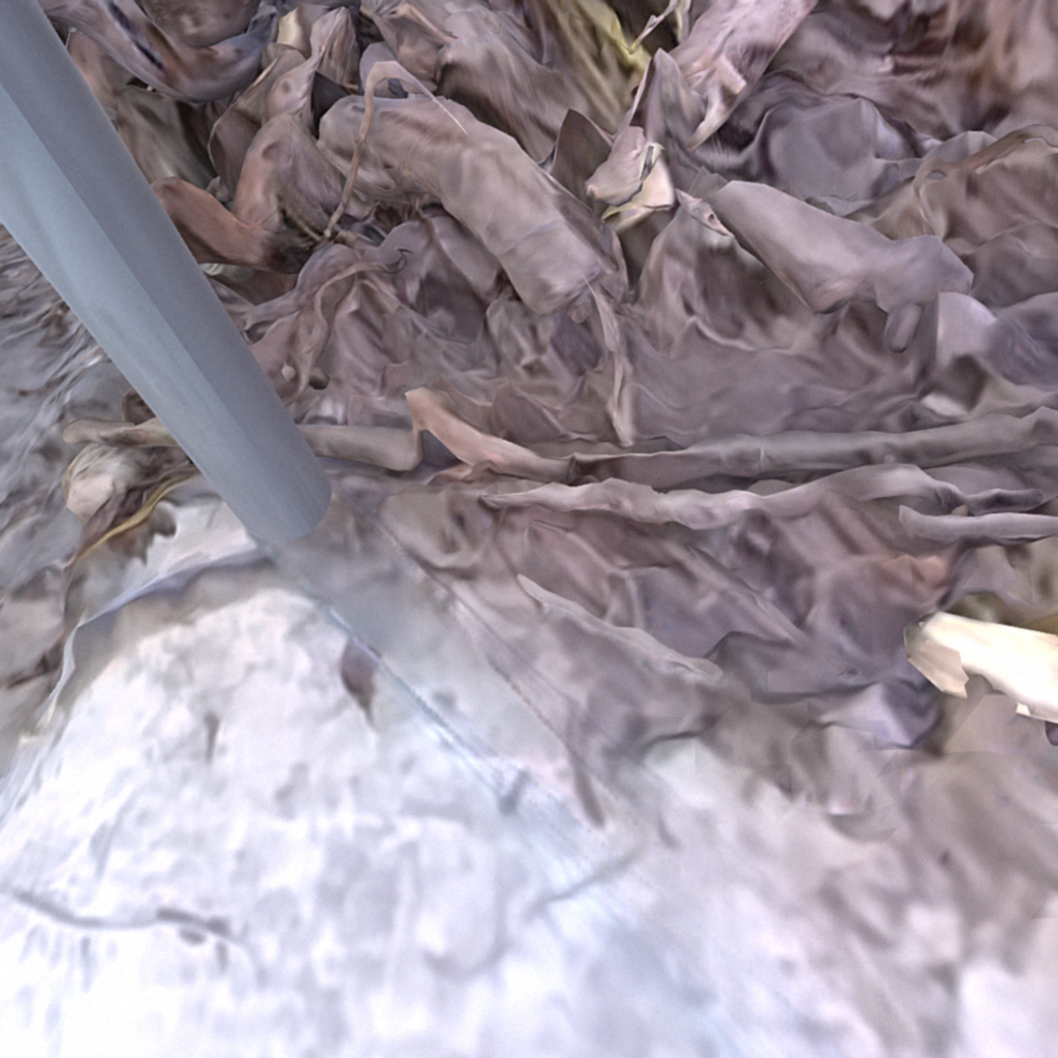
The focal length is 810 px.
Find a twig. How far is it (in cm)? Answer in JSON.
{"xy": [860, 478], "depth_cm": 31.7}
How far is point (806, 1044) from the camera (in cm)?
23.8
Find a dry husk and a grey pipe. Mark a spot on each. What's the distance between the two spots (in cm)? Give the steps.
Dry husk: at (951, 645), depth ≈ 27.3 cm
Grey pipe: at (271, 470), depth ≈ 34.2 cm
Gap across the image ≈ 25.8 cm
Depth gap = 34.2 - 27.3 = 6.9 cm
Straight-line distance = √(gap across the image² + depth gap²) = √(25.8² + 6.9²) = 26.7 cm
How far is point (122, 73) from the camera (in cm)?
58.7
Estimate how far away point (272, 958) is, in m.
0.284
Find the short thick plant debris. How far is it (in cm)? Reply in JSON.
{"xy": [492, 178], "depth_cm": 40.5}
